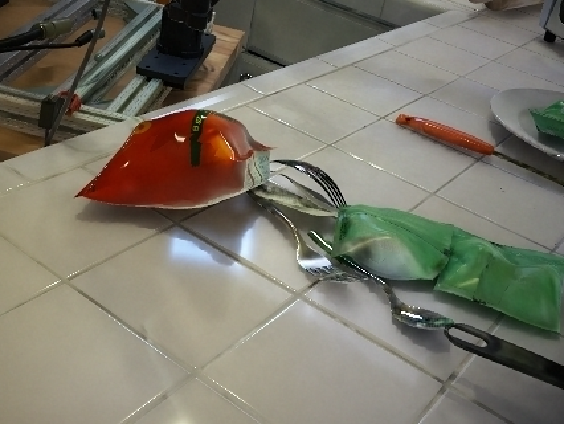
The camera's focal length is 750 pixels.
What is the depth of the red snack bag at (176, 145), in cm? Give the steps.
Actual size ≈ 7.0 cm
Opposite edges: (173, 207), (179, 111)
Size in the image = √((179 − 173)² + (207 − 111)²) = 96 px
Distance from the camera = focal length × actual size / size in the image = 750 × 7.0 / 96 = 54.7 cm
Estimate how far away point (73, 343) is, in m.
0.441
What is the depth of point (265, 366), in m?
0.452
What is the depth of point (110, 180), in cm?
54.1
